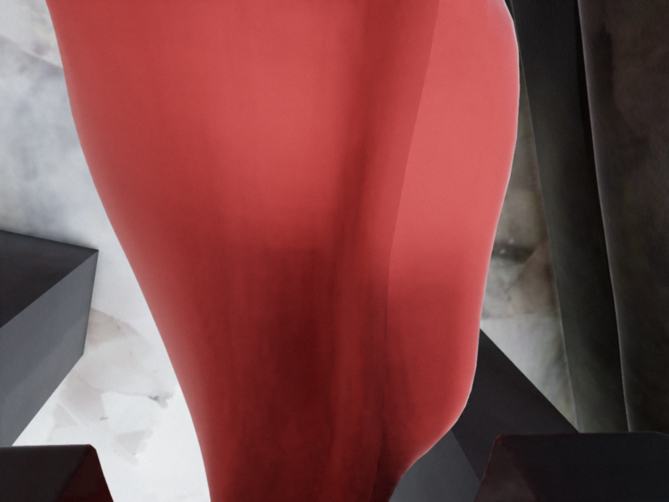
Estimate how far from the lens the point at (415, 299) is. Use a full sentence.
The picture puts the point at (415, 299) at a depth of 7.5 cm.
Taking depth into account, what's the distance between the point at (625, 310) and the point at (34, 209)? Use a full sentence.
A string stretched from the point at (625, 310) to the point at (34, 209) would measure 61.3 cm.
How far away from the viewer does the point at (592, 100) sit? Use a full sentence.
The point at (592, 100) sits 35.6 cm from the camera.
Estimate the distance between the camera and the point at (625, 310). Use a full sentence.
The estimated depth of the point at (625, 310) from the camera is 39.2 cm.
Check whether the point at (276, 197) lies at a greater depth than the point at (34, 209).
no
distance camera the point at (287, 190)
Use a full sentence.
The picture puts the point at (287, 190) at a depth of 7.8 cm.
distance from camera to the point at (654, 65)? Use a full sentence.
As far as I can tell, the point at (654, 65) is 29.0 cm from the camera.
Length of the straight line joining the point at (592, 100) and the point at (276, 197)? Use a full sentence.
Measured in 3D, the distance from the point at (592, 100) to the point at (276, 197) is 35.4 cm.
